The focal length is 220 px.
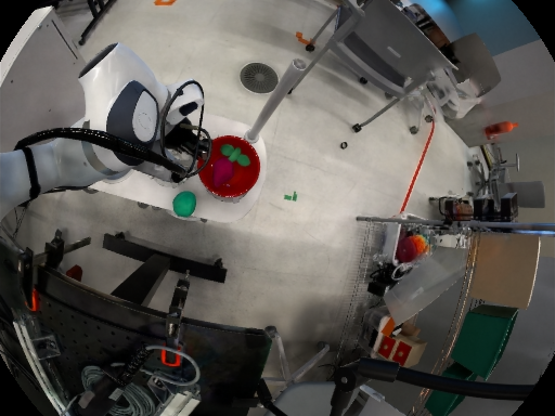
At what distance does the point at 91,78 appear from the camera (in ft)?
0.495

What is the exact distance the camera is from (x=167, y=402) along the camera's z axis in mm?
202

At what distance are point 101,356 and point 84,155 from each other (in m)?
0.306

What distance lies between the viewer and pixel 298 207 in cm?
113.9

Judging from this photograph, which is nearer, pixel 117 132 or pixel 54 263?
pixel 117 132

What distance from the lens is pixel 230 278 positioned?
101.4 centimetres

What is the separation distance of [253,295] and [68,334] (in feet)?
3.031

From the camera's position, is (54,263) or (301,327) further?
(301,327)

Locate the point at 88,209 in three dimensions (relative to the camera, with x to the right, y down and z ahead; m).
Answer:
(-0.930, 0.008, 0.776)

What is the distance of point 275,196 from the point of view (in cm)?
109.8

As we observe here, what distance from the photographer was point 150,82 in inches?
8.96

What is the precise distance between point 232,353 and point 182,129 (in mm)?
389

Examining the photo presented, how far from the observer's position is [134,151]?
0.634 feet

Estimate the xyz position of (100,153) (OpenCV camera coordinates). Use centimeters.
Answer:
(-19.6, -6.0, 17.7)

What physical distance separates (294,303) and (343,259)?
1.284 ft

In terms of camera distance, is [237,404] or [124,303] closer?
[124,303]

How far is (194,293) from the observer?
3.125 feet
